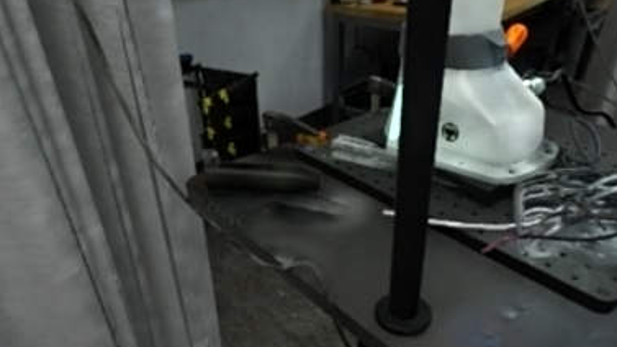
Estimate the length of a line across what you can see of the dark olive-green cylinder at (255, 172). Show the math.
Physical size ≈ 15.2 cm
Endpoints: (203, 169), (322, 177)
Size in pixels = √((322 - 203)² + (177 - 169)²) = 119 px
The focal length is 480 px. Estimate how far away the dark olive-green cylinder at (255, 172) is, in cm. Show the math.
Distance from the camera = focal length · physical size / size in pixels = 480 · 15.2 / 119 = 61.3 cm
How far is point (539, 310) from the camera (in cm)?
43.8
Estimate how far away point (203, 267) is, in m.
1.237
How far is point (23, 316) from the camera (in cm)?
81.9
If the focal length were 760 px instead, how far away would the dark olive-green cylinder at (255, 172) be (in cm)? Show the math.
Distance from the camera = focal length · physical size / size in pixels = 760 · 15.2 / 119 = 97.1 cm
